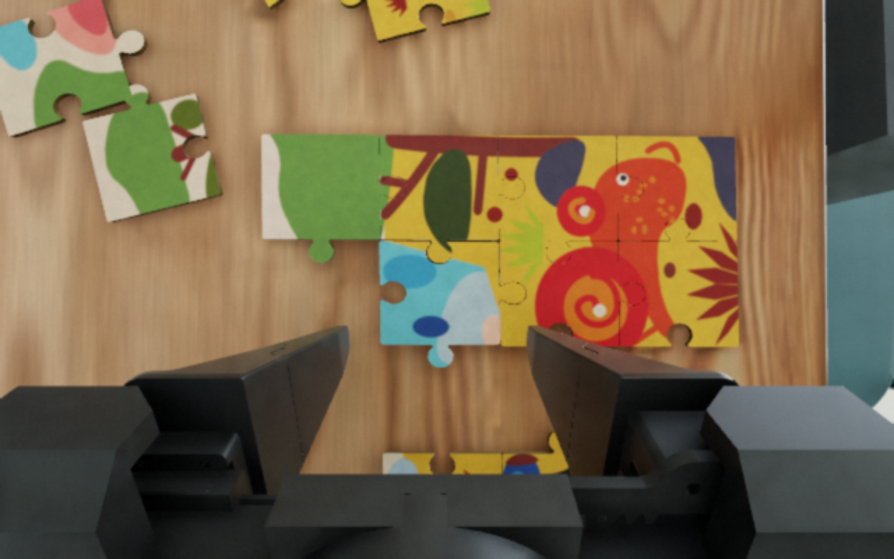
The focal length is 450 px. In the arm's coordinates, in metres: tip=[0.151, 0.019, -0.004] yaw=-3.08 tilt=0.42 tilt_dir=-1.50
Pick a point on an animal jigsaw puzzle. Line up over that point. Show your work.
Animal jigsaw puzzle: at (584, 221)
Where the gripper would land: (440, 324)
Gap right in the image: about 0.071 m
Gap up in the image: about 0.051 m
Image right, in the arm's axes = (cos(yaw), sin(yaw)) = (cos(-3.08), sin(-3.08)) = (-0.998, -0.062)
Image up, in the arm's axes = (-sin(yaw), cos(yaw)) = (0.062, -0.998)
Move = gap right * image right + gap up * image up = 0.071 * (-0.998, -0.062) + 0.051 * (0.062, -0.998) = (-0.068, -0.055) m
New position = tip + move = (0.151, 0.019) + (-0.068, -0.055) = (0.083, -0.036) m
Length of the move = sqrt((-0.068)^2 + (-0.055)^2) = 0.087 m
Already lined up (within 0.02 m)? 0.087 >= 0.02, so no
